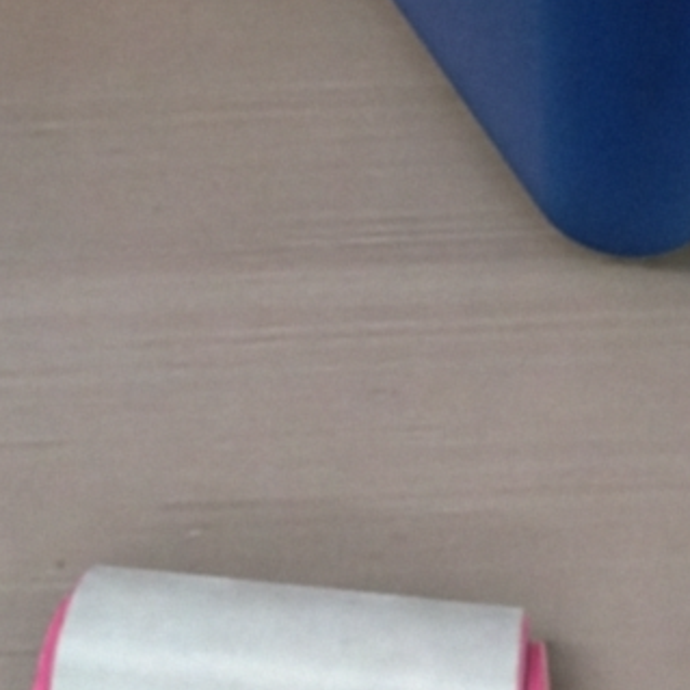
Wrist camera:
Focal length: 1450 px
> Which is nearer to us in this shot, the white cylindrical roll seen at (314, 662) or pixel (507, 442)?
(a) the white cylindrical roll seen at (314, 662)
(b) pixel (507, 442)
a
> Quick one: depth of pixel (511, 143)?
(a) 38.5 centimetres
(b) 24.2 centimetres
a
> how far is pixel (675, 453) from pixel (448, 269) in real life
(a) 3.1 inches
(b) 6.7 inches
a
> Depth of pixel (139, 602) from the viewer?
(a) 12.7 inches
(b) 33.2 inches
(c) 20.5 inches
a
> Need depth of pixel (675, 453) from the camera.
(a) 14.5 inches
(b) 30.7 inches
a
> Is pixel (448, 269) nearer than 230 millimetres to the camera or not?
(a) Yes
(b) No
b
